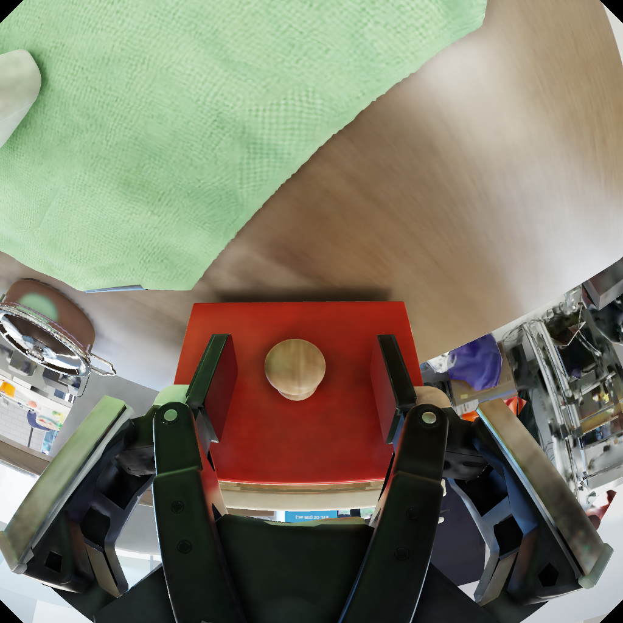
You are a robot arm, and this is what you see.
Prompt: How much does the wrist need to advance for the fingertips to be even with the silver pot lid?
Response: 0.7 inches more.

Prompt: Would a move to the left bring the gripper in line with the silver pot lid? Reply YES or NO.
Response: YES

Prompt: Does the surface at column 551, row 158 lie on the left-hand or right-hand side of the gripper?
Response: Pretty sure it's right.

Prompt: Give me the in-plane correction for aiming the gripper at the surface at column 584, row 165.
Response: 5.3 inches right and 3.6 inches up to line up with the surface at column 584, row 165.

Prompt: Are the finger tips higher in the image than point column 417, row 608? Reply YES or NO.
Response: YES.

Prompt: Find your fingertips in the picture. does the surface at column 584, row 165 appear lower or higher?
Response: The surface at column 584, row 165 is higher in the picture.

